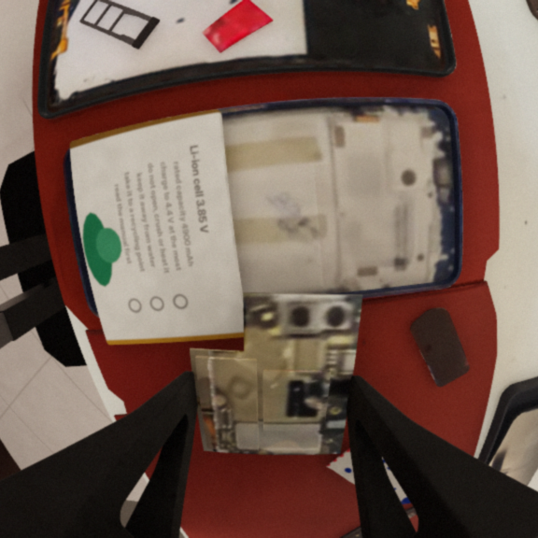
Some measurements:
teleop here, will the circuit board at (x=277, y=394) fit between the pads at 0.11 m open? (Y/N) Y.
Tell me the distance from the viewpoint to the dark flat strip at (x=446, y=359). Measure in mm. 140
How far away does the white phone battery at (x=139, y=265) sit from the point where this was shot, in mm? 113
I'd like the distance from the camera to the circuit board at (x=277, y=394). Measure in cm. 10.3
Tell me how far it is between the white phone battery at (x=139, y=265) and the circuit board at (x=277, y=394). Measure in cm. 6.9
